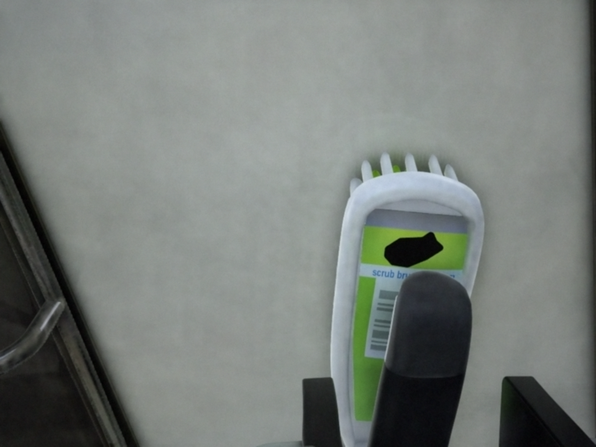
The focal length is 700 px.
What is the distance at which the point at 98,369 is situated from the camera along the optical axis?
0.246m

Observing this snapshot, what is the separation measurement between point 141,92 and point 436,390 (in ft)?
0.380

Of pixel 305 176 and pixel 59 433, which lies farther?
pixel 59 433

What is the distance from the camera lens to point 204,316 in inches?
9.41

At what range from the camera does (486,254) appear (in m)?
0.228

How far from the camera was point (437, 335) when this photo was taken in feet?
0.522

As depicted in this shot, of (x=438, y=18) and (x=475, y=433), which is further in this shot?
(x=475, y=433)

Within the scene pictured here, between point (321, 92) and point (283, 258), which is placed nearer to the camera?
point (321, 92)

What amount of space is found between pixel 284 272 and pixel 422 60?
0.081m

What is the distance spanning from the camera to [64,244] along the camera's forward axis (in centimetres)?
22.6

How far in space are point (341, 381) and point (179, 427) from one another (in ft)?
0.266

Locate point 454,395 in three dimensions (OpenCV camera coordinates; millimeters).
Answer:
(37, 41, 168)

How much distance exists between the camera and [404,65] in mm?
199

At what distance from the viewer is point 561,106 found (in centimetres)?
20.5

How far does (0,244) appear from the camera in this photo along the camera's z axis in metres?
0.246

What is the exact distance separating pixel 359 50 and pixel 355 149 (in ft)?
0.098

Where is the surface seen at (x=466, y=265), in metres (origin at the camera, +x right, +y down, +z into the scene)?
(0.047, 0.012, 0.194)

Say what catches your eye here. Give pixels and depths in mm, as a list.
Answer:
- burner grate [39, 330]: 213 mm
- white green brush [410, 338]: 160 mm
